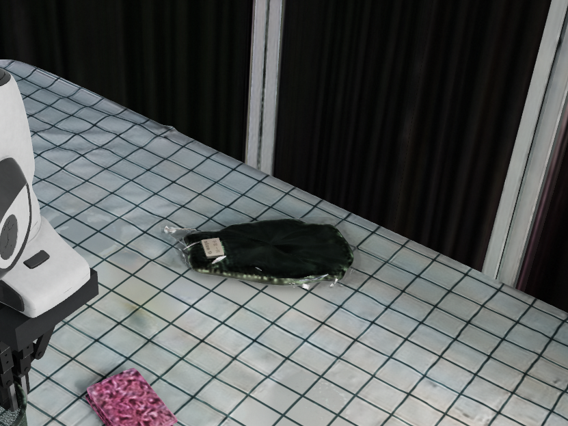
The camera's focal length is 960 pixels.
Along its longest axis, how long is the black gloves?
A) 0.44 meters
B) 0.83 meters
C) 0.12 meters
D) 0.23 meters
D) 0.23 meters
